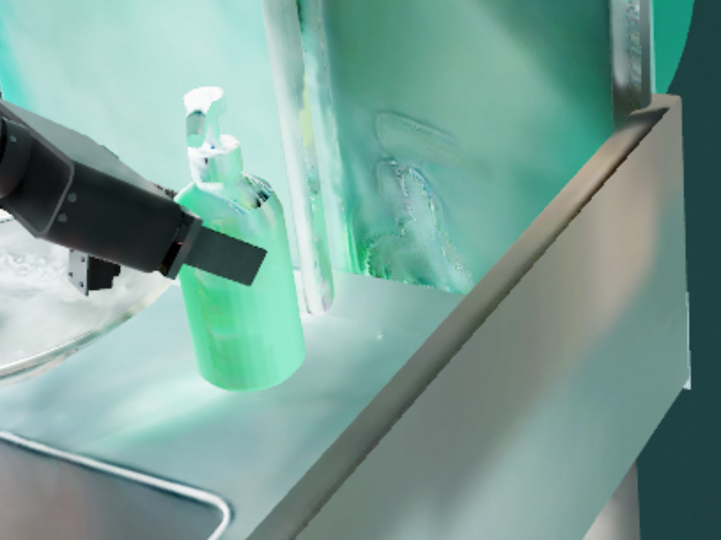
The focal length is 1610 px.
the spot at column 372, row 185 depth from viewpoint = 102cm
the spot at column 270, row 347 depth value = 98cm
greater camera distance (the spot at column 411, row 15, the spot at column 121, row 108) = the spot at column 121, row 108
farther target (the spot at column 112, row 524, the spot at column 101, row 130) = the spot at column 101, row 130
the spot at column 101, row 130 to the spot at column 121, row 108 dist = 3cm
